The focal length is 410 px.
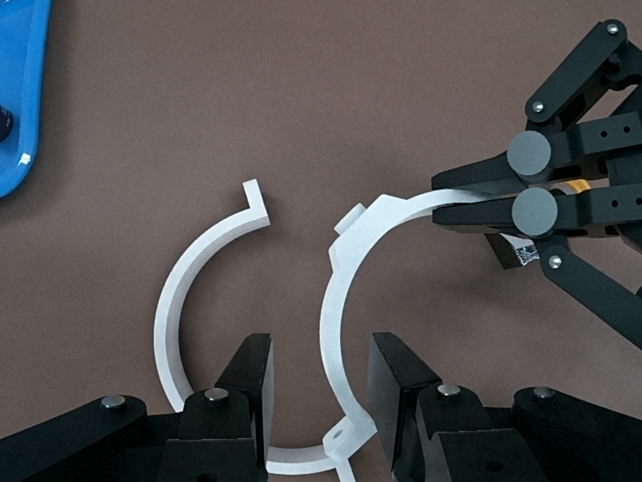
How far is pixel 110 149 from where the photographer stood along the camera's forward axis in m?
0.269

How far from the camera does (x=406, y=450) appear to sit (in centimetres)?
7.8

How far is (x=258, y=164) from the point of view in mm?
273

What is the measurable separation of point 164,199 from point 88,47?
162mm

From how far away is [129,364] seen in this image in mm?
246

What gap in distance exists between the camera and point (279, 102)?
28.1cm

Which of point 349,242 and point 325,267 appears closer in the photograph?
point 349,242

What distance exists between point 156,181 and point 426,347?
21.3cm

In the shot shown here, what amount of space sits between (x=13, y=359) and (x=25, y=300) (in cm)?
4.7

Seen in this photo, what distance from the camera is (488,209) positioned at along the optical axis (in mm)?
152

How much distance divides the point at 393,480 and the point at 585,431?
40 millimetres

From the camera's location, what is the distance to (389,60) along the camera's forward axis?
0.291 metres

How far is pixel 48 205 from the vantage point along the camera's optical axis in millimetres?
260

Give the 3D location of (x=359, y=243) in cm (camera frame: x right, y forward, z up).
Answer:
(1.5, 16.0, -0.1)

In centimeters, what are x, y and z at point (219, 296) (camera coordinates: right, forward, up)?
(-6.5, 25.7, -3.6)

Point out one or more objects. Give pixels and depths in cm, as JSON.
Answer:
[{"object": "white curved bracket", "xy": [362, 224], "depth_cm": 16.1}]

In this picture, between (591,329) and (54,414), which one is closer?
(54,414)

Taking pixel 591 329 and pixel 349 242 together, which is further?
pixel 591 329
